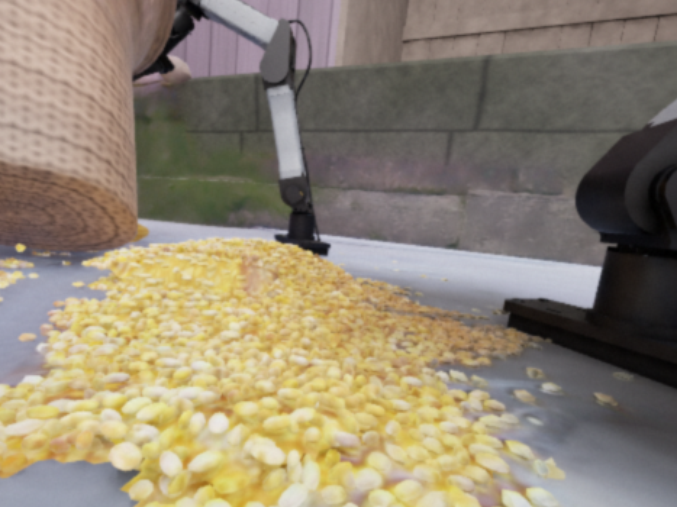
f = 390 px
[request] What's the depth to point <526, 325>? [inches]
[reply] around 14.6 inches
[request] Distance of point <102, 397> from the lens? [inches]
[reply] around 6.2 inches
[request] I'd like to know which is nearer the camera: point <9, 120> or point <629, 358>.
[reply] point <629, 358>
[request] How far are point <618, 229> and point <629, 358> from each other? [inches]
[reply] around 3.8 inches
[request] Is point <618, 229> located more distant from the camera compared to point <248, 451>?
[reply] yes
